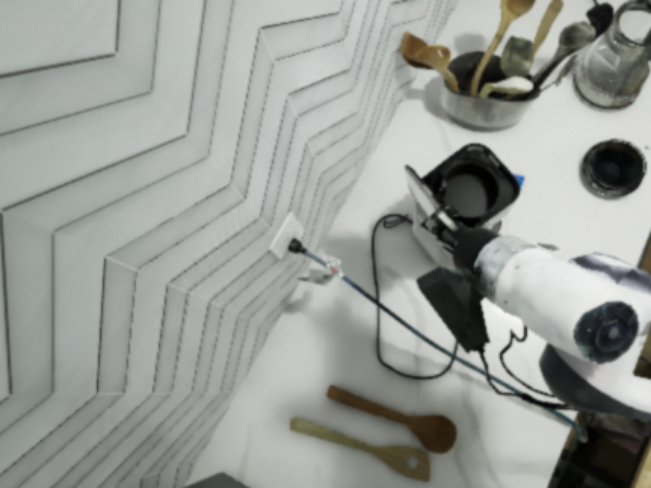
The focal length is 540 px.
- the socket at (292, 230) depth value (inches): 39.7
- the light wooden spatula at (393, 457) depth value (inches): 44.1
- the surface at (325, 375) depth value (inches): 46.8
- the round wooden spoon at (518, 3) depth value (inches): 42.0
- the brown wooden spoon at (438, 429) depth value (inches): 43.8
